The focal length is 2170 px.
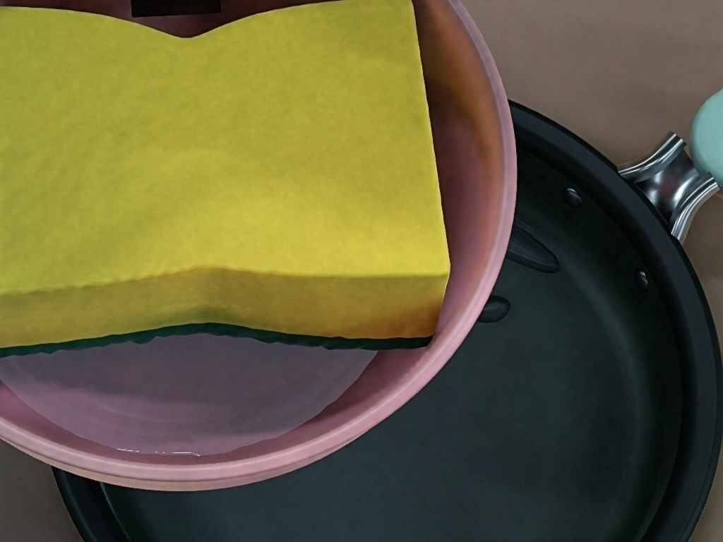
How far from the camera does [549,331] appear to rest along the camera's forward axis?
0.560m

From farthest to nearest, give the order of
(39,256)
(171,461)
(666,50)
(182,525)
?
(666,50), (182,525), (171,461), (39,256)

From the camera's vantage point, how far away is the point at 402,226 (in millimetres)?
424

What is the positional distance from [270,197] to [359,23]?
0.152ft

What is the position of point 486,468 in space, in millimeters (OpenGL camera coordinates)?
(31, -49, -542)

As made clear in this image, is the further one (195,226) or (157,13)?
(157,13)

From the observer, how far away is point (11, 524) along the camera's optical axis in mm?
533

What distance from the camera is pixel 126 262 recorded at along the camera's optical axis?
1.354ft

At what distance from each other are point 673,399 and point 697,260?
0.171 ft

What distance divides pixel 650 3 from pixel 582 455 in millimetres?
140

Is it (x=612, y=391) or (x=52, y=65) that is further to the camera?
(x=612, y=391)

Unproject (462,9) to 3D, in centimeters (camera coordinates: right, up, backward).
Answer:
(2.1, 5.4, -44.8)

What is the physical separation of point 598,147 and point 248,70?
0.573ft

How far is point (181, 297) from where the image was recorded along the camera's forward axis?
42.2 cm

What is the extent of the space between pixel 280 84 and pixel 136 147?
0.108ft

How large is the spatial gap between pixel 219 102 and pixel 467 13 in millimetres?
56

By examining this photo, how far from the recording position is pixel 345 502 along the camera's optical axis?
21.12 inches

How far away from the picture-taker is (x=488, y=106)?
0.443 metres

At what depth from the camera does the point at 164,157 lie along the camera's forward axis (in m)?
0.425

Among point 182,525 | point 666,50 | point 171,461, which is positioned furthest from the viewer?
point 666,50

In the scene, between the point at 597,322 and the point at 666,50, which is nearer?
the point at 597,322

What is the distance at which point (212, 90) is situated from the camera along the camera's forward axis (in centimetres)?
43.4

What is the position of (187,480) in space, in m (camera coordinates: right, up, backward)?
(-0.032, -0.039, -0.405)
